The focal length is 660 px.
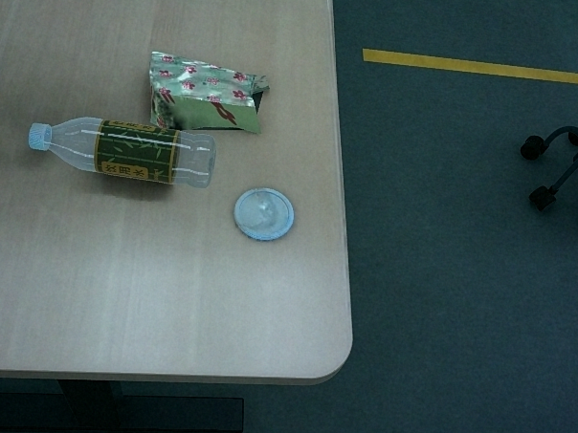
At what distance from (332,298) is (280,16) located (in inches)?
18.04

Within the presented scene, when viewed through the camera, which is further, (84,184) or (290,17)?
(290,17)

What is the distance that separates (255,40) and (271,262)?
35.8cm

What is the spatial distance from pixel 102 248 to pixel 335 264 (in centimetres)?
26.6

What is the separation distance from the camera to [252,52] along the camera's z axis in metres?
0.934

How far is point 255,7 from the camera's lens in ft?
3.226

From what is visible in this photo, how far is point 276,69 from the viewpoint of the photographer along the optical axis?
0.924m

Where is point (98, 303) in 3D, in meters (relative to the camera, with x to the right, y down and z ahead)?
(-0.204, 0.093, 0.706)

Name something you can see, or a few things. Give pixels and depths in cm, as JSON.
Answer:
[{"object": "shiny floral snack pack", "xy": [181, 79], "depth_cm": 83.8}, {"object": "clear water bottle", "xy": [182, 158], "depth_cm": 75.1}]

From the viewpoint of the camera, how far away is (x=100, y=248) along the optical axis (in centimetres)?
74.0

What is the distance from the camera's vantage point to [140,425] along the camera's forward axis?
1.293 meters

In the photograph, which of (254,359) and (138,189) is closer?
(254,359)

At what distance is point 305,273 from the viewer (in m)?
0.762

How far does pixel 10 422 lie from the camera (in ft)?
4.139

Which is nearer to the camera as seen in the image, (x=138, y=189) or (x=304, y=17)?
(x=138, y=189)

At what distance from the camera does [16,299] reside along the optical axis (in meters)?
0.695

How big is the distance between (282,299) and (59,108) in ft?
1.231

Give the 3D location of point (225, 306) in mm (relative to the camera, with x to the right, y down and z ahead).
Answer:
(-70, 99, 726)
